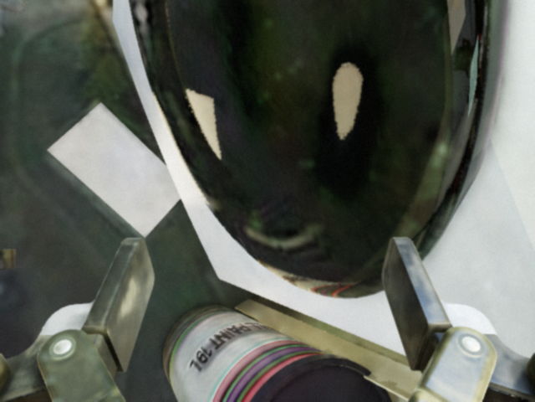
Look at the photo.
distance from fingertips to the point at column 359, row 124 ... 13.9 cm.
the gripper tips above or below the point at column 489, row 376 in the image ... Above.
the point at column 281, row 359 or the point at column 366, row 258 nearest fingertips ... The point at column 366, row 258.
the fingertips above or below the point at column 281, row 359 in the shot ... Above.
